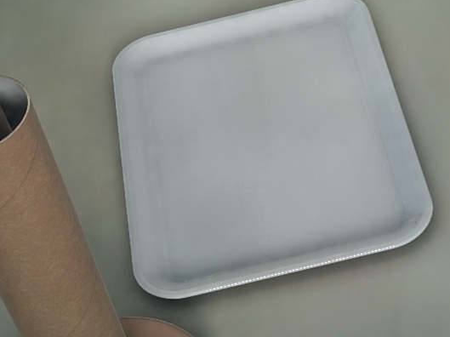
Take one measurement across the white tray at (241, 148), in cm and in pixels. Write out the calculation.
Actual span ≈ 19.5 cm
Edge pixels: (123, 176), (401, 110)
Span in pixels = √((401 − 123)² + (176 − 110)²) = 286 px
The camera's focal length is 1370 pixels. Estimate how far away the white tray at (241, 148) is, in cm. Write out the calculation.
Depth = focal length × actual span / span in pixels = 1370 × 19.5 / 286 = 93.4 cm
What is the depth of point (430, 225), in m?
0.870
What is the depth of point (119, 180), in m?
0.950
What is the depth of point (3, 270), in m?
0.652
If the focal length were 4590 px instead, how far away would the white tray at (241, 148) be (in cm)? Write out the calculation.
Depth = focal length × actual span / span in pixels = 4590 × 19.5 / 286 = 313.0 cm
